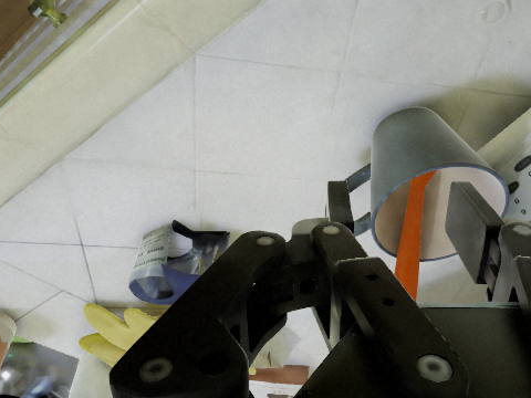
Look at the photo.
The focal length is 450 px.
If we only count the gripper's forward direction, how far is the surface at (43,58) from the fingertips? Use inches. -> 10.8 in
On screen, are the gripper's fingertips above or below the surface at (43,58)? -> below
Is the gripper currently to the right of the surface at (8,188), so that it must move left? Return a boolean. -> true
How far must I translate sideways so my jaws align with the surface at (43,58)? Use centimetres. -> left 27.2 cm
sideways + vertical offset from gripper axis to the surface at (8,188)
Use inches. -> left 11.5 in, then down 3.0 in
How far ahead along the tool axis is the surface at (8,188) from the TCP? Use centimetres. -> 20.6 cm
